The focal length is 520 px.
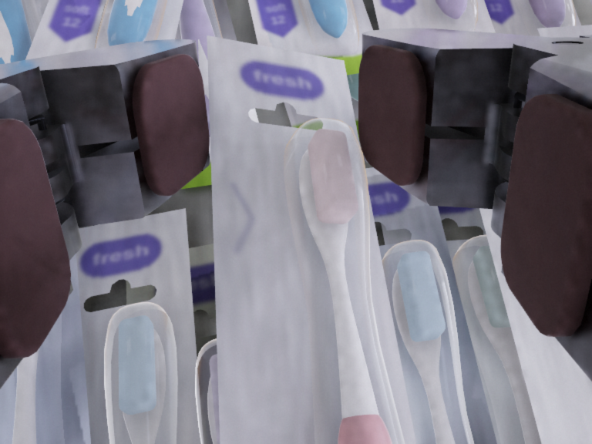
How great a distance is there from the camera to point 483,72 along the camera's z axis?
0.101 meters

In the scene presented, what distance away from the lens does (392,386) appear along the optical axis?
0.409ft

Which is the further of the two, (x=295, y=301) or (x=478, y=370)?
(x=478, y=370)

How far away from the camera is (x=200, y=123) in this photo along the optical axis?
0.438 feet

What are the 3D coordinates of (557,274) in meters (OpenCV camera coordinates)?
(0.032, 0.006, 0.064)

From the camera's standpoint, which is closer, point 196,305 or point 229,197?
point 229,197

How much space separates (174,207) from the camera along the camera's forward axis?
0.184 metres

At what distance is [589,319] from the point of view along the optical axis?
0.204ft

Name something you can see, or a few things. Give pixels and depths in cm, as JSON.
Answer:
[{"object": "pink toothbrush packet", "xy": [326, 345], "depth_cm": 11.6}]

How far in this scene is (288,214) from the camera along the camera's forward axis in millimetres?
137

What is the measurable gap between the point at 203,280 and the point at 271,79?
0.067m

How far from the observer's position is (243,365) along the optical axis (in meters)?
0.115

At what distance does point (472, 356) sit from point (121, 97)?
120 mm

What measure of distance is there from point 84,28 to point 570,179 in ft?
0.569

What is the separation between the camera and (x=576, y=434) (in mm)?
131

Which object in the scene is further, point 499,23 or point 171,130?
point 499,23

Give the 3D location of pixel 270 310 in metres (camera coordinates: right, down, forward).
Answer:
(-0.006, 0.021, 0.123)
